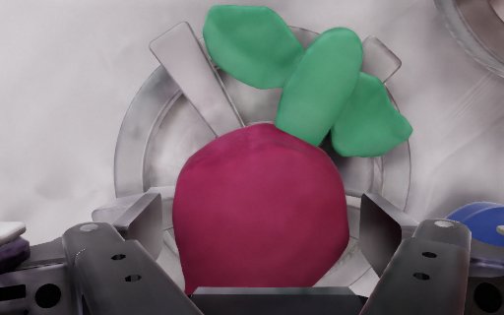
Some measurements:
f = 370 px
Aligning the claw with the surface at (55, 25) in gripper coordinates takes 87 mm left and 76 mm up.
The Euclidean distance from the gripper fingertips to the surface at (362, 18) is 95 mm.
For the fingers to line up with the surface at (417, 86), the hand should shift 71 mm right.
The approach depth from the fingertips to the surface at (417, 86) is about 31 mm.
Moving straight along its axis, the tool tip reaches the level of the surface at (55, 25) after 25 mm.
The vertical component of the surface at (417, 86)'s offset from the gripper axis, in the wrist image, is 50 mm up.
